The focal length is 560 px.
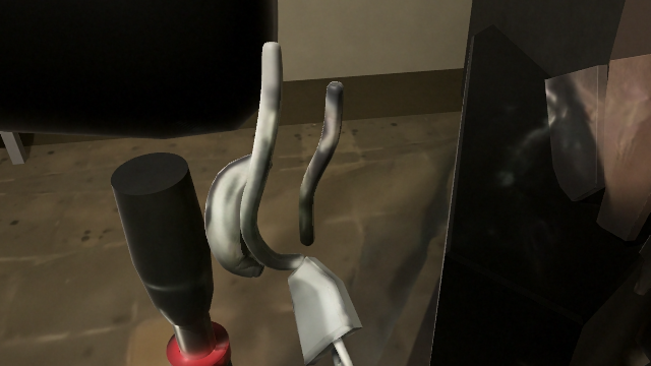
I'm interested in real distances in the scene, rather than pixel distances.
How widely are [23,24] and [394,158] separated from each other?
1.297 m

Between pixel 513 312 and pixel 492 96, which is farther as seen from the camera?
pixel 492 96

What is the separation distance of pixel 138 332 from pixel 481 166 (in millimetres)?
673

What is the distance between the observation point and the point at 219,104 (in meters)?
0.242

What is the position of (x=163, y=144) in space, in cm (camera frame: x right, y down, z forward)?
(-45.1, -10.6, 156.4)

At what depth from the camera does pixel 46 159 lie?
151.7 cm

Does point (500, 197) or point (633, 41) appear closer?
point (633, 41)

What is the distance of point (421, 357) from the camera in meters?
0.966

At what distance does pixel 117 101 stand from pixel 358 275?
3.068 feet

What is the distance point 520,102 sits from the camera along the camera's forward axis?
107.3 centimetres

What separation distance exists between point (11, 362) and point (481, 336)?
79.3 cm

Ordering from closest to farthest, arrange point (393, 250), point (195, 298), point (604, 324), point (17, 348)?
1. point (195, 298)
2. point (604, 324)
3. point (17, 348)
4. point (393, 250)

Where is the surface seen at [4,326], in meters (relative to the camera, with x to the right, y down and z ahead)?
(-0.595, 0.267, 1.042)

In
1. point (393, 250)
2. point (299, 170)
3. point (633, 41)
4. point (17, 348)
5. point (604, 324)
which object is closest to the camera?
point (633, 41)

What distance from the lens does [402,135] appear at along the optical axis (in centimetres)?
157.5

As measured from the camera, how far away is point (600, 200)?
81.7 centimetres

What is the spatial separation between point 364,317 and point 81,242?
2.123 ft

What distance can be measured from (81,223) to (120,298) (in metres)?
0.284

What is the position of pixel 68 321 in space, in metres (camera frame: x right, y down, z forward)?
(-0.479, 0.259, 1.048)

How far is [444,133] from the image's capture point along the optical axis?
1579 mm

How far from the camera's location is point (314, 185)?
0.259 metres

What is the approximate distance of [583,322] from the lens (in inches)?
25.21

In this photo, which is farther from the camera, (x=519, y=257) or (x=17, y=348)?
(x=17, y=348)
